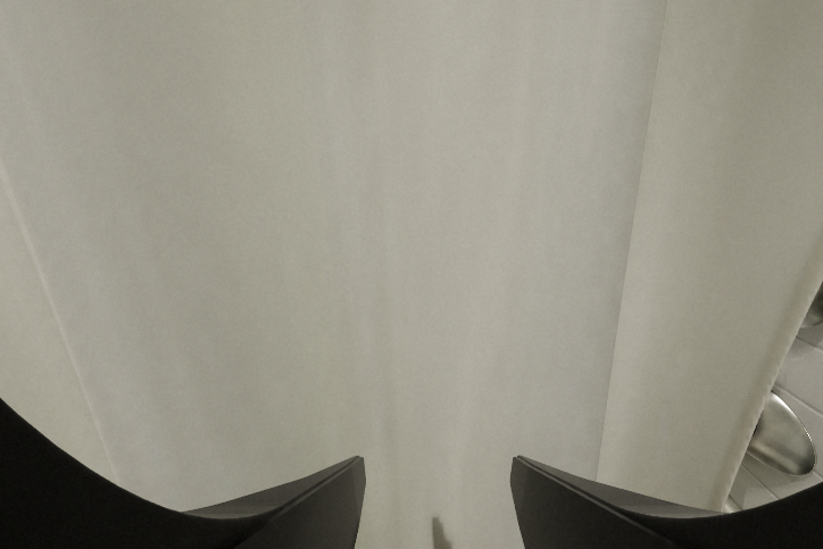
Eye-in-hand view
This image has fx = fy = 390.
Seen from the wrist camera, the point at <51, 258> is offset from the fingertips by 0.13 m to the left.
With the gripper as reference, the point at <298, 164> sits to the left.
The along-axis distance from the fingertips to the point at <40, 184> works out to 0.04 m.
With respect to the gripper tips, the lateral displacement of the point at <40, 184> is 0.12 m to the left.
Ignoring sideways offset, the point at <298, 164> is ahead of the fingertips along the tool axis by 0.12 m.
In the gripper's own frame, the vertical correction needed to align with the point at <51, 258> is 0.05 m up.
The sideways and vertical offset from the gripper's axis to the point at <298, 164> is 0.07 m to the left and 0.07 m up.
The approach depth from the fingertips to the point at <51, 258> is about 0.04 m.
